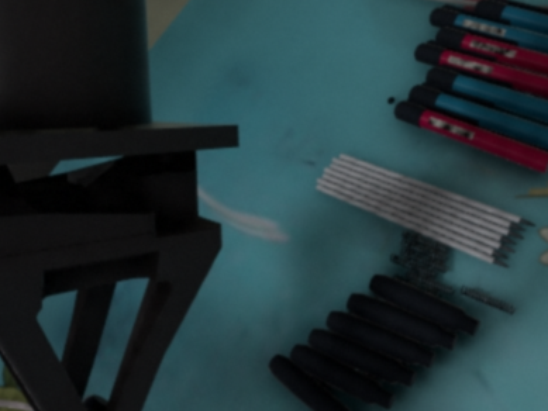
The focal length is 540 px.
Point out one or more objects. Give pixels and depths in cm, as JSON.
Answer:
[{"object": "black grip", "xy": [389, 375], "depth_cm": 23.6}, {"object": "white refill", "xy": [462, 206], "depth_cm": 26.5}]

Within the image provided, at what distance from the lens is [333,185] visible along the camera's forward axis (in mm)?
299

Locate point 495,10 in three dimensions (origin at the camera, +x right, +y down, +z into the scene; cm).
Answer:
(12.4, -10.9, 30.1)

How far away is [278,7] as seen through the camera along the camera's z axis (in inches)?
15.33

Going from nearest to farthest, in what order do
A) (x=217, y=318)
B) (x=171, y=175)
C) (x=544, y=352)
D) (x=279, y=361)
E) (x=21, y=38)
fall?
(x=21, y=38) < (x=171, y=175) < (x=544, y=352) < (x=279, y=361) < (x=217, y=318)

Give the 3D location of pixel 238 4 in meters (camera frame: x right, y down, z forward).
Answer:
(-0.027, -0.154, 0.408)

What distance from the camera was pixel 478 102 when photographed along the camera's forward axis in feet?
0.927

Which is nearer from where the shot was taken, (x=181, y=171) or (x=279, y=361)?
(x=181, y=171)

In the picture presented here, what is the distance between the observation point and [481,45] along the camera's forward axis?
294mm

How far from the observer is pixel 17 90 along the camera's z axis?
13.1 centimetres

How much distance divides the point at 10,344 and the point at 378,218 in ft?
0.639

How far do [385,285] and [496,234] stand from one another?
0.186 feet

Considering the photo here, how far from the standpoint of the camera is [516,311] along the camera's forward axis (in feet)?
0.783

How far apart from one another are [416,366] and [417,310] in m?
0.025

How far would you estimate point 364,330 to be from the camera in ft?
0.813

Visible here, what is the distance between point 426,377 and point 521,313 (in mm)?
50

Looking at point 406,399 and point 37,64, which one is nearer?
point 37,64

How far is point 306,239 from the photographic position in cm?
29.4
